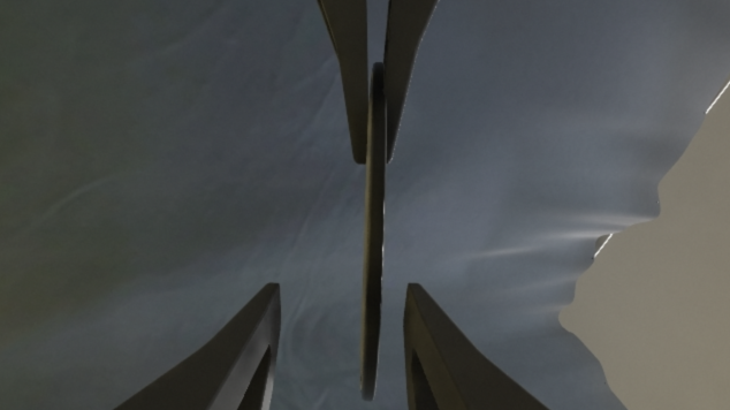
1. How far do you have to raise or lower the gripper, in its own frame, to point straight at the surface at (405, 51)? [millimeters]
You'd move 57 mm up.
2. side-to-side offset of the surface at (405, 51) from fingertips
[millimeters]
Estimate: 14 mm right.
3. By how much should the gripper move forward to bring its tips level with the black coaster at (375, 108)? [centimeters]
Close to 2.6 cm.
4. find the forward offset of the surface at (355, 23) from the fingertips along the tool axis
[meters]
Estimated 0.030 m.
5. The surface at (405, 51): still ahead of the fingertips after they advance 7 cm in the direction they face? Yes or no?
No
